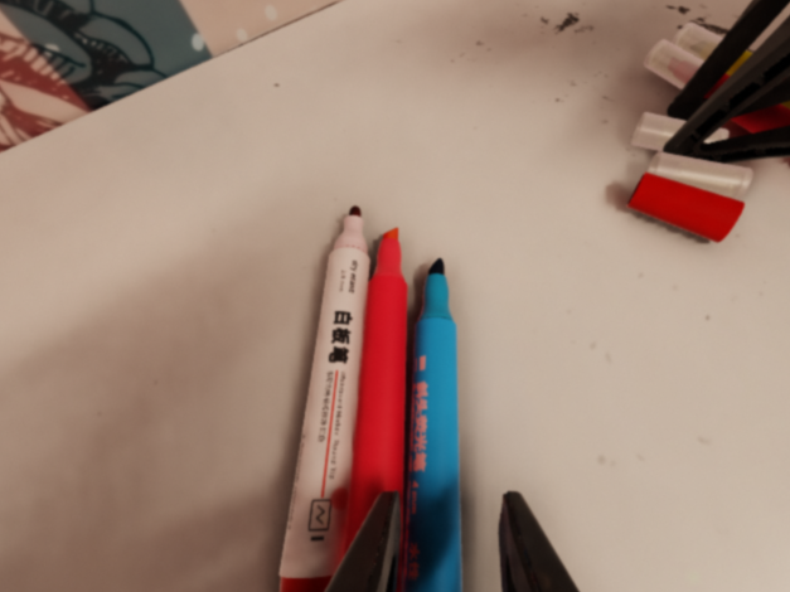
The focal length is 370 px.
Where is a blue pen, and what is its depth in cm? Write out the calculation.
Pixel: (434, 418)
Opposite edges: (407, 497), (459, 497)
Span in the image = 459 - 407 = 52 px
Physical span ≈ 1.4 cm
Depth = focal length × physical span / span in the image = 370 × 1.4 / 52 = 10.0 cm
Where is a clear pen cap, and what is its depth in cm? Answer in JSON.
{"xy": [653, 135], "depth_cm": 17.5}
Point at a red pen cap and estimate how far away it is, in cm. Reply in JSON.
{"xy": [715, 216], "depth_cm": 14.6}
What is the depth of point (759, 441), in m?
0.118
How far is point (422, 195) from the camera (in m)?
0.175
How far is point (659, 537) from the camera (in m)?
0.106
